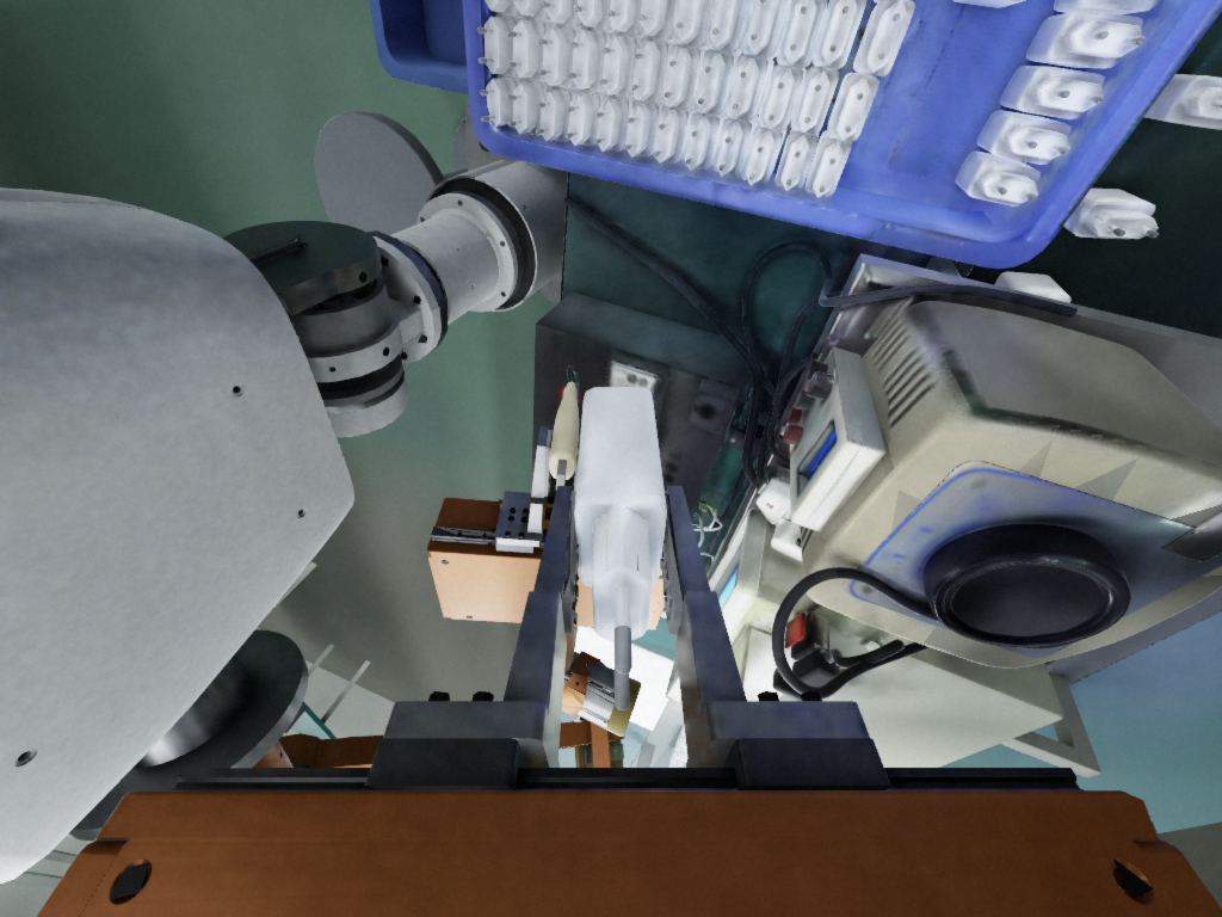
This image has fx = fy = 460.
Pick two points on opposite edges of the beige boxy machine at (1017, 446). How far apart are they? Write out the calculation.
Actual size ~ 23.5 cm
Opposite edges: (958, 656), (1053, 324)
Size in the image = sqrt((1053 - 958)**2 + (656 - 324)**2) = 345 px
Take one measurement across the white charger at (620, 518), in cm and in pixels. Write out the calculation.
Actual size ~ 9.3 cm
Opposite edges: (620, 386), (620, 710)
Size in the image = 710 - 386 = 324 px
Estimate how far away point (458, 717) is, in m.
0.081
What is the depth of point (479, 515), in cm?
30.2
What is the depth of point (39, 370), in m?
0.185
